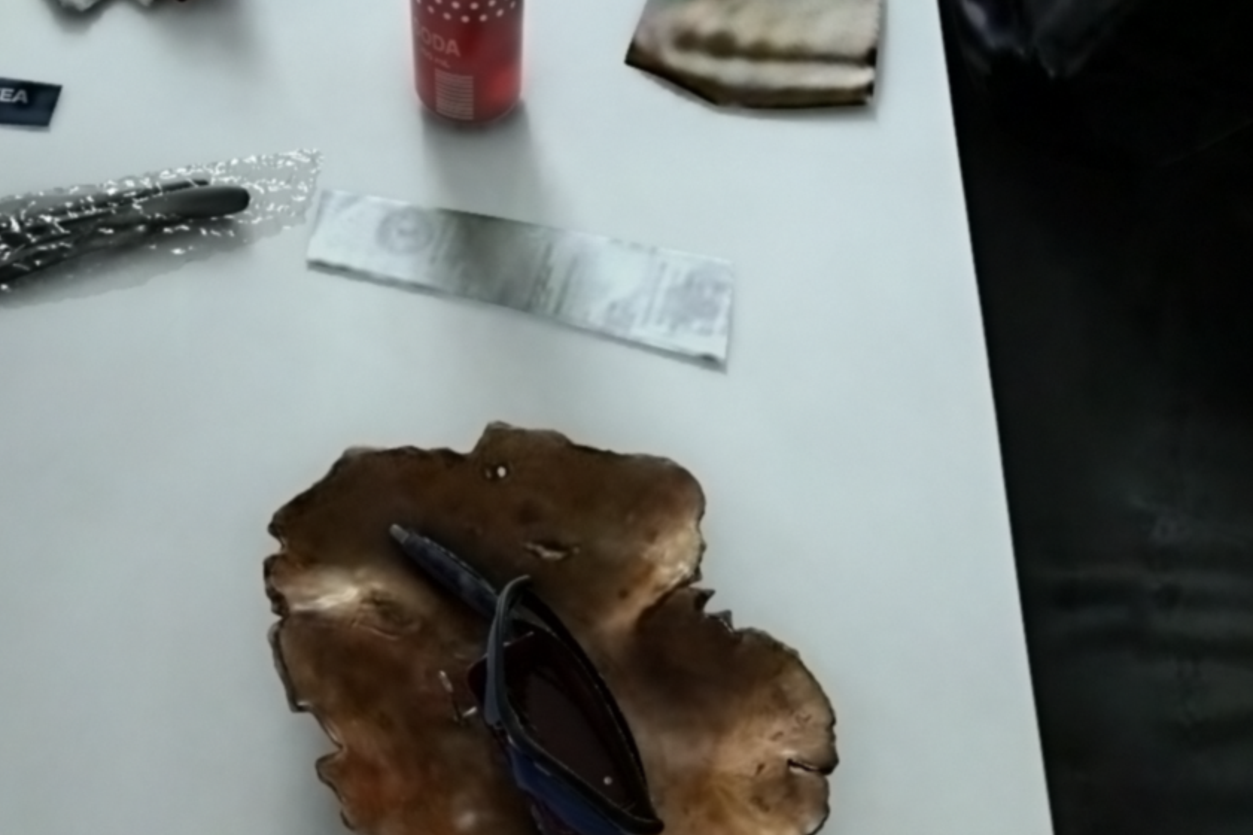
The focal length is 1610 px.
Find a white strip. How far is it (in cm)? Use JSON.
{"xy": [644, 292], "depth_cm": 93.8}
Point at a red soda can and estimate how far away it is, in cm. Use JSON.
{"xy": [453, 14], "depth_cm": 90.8}
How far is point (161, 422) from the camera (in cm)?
87.2
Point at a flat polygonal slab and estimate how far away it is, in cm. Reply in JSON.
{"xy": [826, 38], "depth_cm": 103.6}
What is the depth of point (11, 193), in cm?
93.6
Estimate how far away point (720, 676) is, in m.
0.79
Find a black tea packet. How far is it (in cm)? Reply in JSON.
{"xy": [2, 106], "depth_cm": 96.3}
